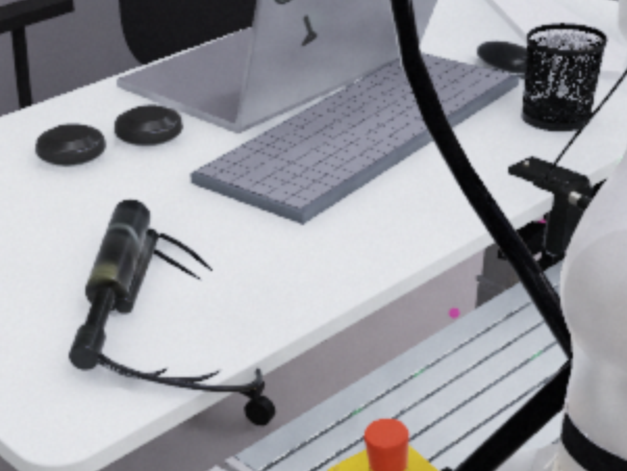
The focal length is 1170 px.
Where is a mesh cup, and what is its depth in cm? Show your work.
Position in the image: (557, 119)
Opposite edges: (559, 130), (568, 22)
Size in the image = sqrt((568 - 559)^2 + (130 - 22)^2) = 108 px
Actual size: about 12.8 cm
Distance from the camera = focal length * actual size / size in the image = 1170 * 12.8 / 108 = 138.7 cm
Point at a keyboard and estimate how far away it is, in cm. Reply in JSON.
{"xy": [344, 146], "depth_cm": 129.1}
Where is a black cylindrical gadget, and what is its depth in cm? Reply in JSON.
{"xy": [132, 257], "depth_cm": 108.5}
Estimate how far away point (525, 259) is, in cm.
87.2
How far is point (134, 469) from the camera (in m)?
2.150
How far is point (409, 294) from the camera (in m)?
2.590
